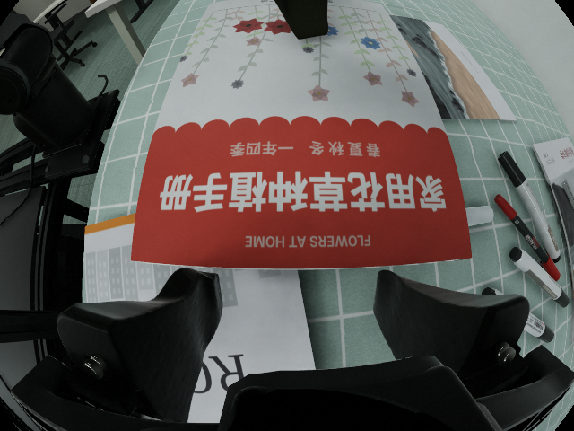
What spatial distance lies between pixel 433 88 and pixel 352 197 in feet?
0.67

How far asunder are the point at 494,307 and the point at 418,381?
0.143 feet

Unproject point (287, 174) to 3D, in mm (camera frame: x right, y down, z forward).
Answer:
(0, -18, 105)

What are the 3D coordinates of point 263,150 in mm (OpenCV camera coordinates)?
(-11, -31, 108)

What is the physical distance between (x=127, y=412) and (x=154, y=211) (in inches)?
3.47

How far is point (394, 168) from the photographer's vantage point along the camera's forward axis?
105mm

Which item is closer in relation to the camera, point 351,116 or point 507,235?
point 351,116

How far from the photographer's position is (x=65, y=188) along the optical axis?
0.26 meters

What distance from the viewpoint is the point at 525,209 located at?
0.529 ft

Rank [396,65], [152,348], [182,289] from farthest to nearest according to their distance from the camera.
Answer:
[396,65] > [182,289] > [152,348]

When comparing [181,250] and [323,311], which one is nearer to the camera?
[181,250]

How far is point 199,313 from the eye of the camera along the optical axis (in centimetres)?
8.1

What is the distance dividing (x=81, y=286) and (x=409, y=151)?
67.7 cm

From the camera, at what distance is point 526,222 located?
0.521 ft

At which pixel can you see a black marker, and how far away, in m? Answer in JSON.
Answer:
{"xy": [536, 247], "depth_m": 0.140}

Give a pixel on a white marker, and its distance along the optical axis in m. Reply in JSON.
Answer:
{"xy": [529, 268], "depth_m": 0.132}

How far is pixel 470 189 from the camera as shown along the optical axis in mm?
167

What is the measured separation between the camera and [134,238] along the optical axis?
98 millimetres

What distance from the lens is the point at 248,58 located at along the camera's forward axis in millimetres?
128
